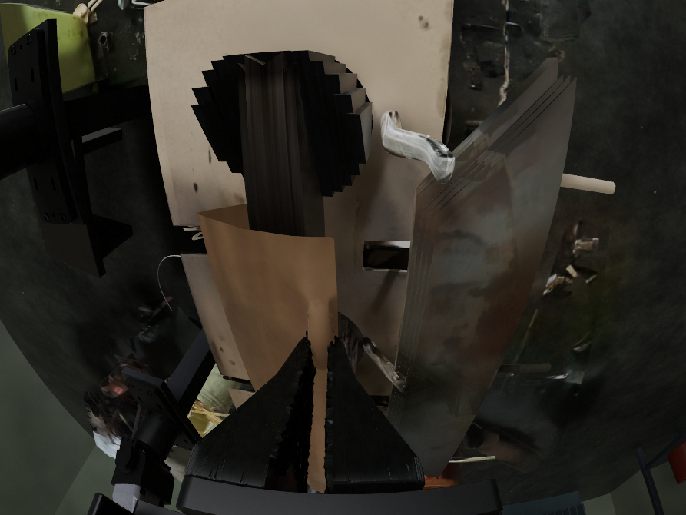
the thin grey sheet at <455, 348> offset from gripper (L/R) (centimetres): right: 9.0
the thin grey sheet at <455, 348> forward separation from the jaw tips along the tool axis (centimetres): 5.9
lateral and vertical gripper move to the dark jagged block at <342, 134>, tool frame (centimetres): right: 0.8, up: 7.3
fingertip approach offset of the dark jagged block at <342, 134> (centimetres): 6.5
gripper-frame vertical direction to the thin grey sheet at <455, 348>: down
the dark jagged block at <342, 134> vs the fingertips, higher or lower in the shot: higher
